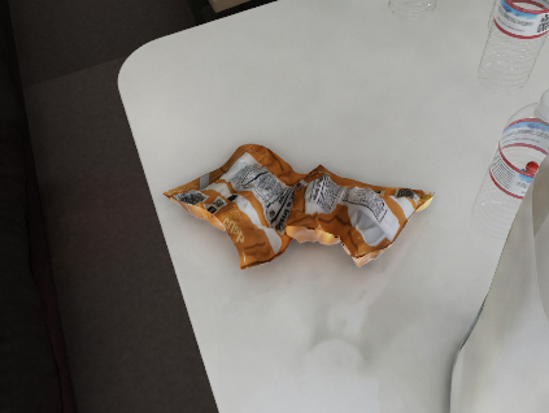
(1) How far is the orange snack bag at (373, 231) from the spot at pixel (273, 357)?
A. 80 mm B. 159 mm
Solution: B. 159 mm
(2) What distance separates the orange snack bag at (373, 231) from the camera?
A. 562 mm B. 287 mm
Solution: A. 562 mm
(3) Need to know how much deeper the spot at pixel (149, 400) is than the spot at pixel (434, 343).
A. 1240 mm B. 2114 mm C. 728 mm D. 3603 mm
Solution: C. 728 mm
(4) Which is nearest the camera out of the spot at pixel (422, 177) and the spot at pixel (273, 357)?
A. the spot at pixel (273, 357) B. the spot at pixel (422, 177)
Solution: A. the spot at pixel (273, 357)
(5) How far apart, point to point, are the spot at pixel (434, 343) and the spot at pixel (504, 356)?
A. 115 mm B. 227 mm C. 447 mm
Solution: B. 227 mm
(6) The spot at pixel (323, 290) or the spot at pixel (469, 105): which one is farther away from the camera?
A. the spot at pixel (469, 105) B. the spot at pixel (323, 290)
Solution: A. the spot at pixel (469, 105)
(7) How far is the spot at pixel (504, 356) from where the picture was taken?
A. 181 mm B. 335 mm
Solution: B. 335 mm
(8) How far apart, point to point, are the spot at pixel (469, 105) and the spot at pixel (323, 290)?
A. 313 mm B. 492 mm
Solution: A. 313 mm
